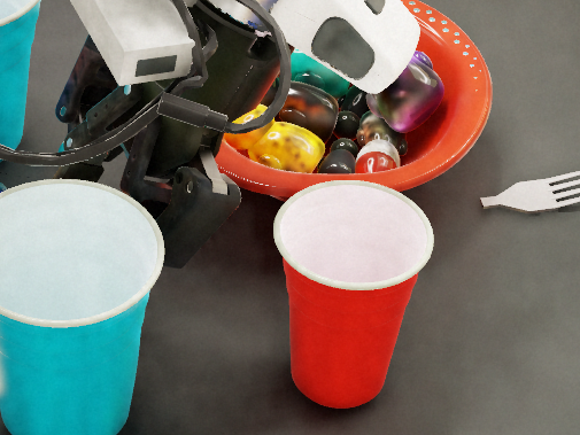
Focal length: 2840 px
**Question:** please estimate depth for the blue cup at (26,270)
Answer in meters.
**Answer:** 1.39 m from the camera.

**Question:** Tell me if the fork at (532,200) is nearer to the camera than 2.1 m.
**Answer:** Yes.

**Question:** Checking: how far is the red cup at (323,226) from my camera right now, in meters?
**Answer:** Roughly 1.41 m.

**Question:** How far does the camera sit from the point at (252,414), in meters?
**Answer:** The camera is 1.42 m from the point at (252,414).

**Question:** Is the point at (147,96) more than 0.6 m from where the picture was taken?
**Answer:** Yes.

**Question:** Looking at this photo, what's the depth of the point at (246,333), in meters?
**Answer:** It's roughly 1.46 m from the lens.

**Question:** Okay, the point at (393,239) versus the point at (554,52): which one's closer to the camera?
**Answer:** The point at (393,239) is closest.

